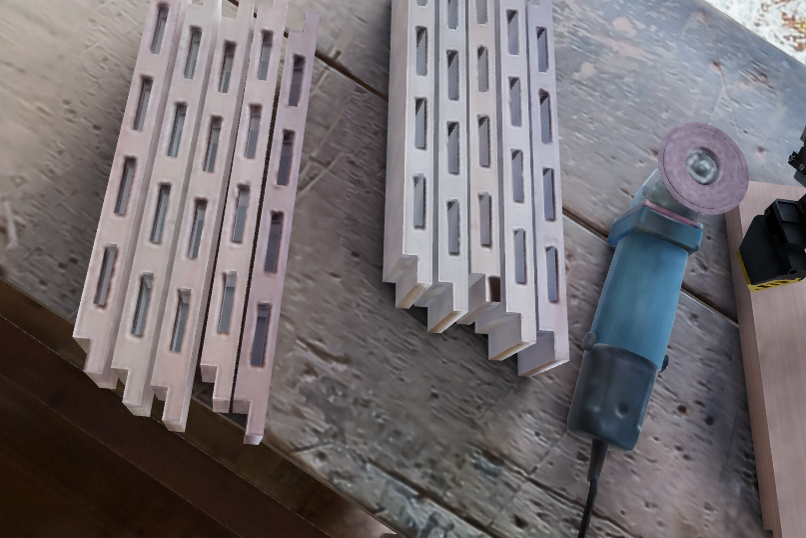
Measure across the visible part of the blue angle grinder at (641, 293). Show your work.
Real span ≈ 28.3 cm
Endpoints: (579, 437), (714, 127)
Apparent span = √((714 − 579)² + (437 − 127)²) = 338 px
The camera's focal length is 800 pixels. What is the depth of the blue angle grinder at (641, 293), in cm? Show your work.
Depth = focal length × real span ÷ apparent span = 800 × 28.3 ÷ 338 = 67.0 cm
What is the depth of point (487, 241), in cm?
61.9
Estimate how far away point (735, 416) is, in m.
0.691
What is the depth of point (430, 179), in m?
0.623
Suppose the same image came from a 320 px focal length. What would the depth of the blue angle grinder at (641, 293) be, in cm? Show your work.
Depth = focal length × real span ÷ apparent span = 320 × 28.3 ÷ 338 = 26.8 cm
